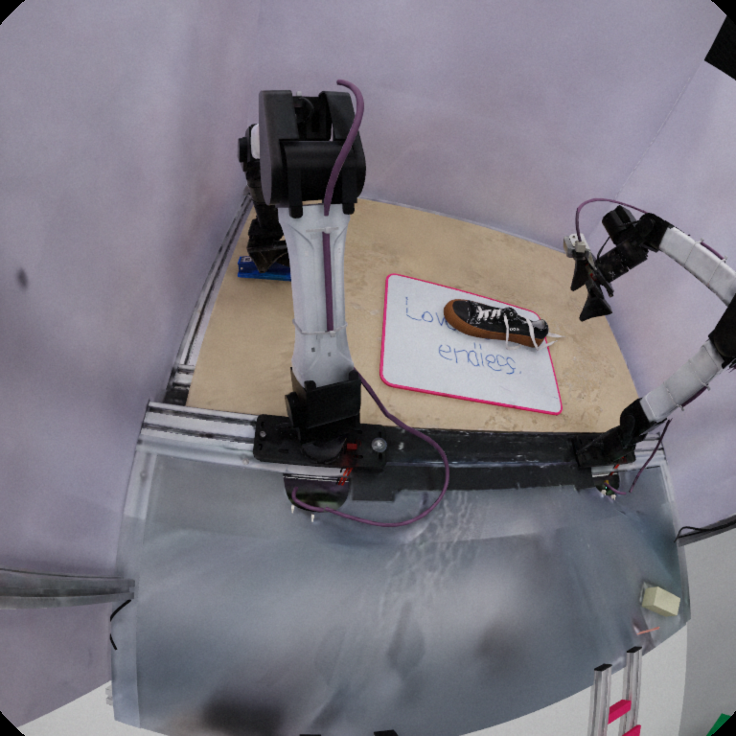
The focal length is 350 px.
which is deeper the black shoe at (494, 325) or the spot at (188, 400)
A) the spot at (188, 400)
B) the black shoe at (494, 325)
B) the black shoe at (494, 325)
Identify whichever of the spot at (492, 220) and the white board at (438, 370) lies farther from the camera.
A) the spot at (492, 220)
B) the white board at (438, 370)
A) the spot at (492, 220)
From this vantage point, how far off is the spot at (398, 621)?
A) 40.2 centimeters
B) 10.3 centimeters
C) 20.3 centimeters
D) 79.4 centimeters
A) 40.2 centimeters
